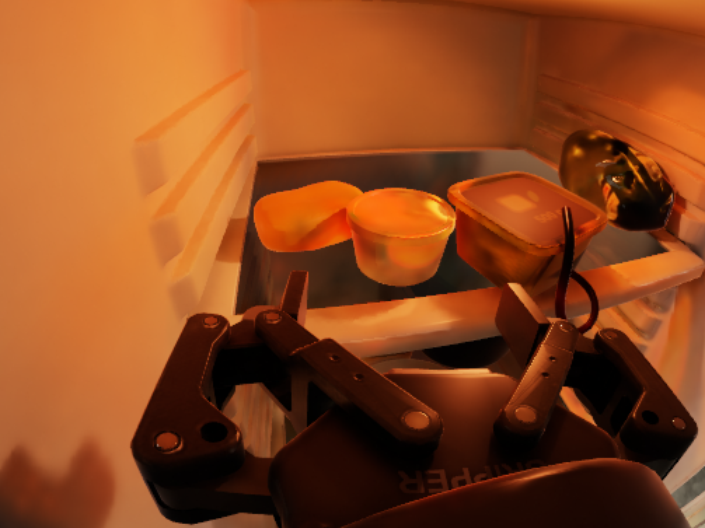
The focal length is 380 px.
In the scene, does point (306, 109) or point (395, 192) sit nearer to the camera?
point (395, 192)

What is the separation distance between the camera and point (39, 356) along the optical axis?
0.308ft

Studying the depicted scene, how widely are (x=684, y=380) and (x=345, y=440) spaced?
0.484 m

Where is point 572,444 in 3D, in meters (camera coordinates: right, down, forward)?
(0.051, 0.043, 0.071)

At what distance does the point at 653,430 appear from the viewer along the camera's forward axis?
6.9cm

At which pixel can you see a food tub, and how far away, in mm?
(540, 226), 236 mm

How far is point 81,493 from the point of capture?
0.328 ft

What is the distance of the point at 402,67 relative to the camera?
487mm

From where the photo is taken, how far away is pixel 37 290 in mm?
95

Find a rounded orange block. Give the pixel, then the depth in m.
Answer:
[285, 216], 0.290 m

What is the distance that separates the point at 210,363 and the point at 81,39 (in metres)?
0.139

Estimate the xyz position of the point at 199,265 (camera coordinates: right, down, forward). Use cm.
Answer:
(-10.5, 0.2, 24.5)

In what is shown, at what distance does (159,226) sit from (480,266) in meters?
0.224

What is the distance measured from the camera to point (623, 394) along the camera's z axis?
0.309 feet

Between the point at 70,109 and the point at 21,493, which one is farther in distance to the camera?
the point at 70,109

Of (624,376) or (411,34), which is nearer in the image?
(624,376)

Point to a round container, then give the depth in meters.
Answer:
(397, 254), 0.253 meters

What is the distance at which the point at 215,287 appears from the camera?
10.69 inches

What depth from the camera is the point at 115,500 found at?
12.1 cm

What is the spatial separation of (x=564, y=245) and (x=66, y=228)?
0.258m
